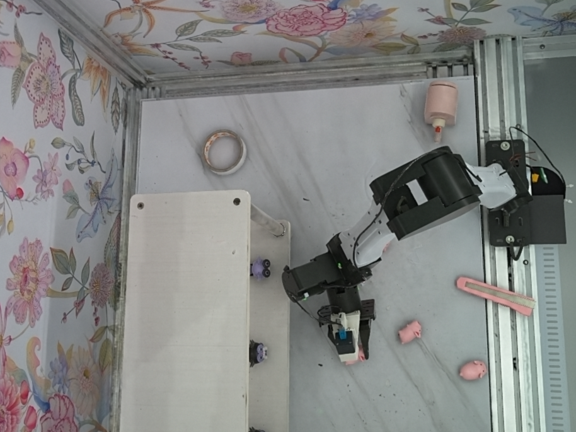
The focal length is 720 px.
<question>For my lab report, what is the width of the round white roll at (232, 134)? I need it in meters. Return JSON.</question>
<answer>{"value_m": 0.10}</answer>
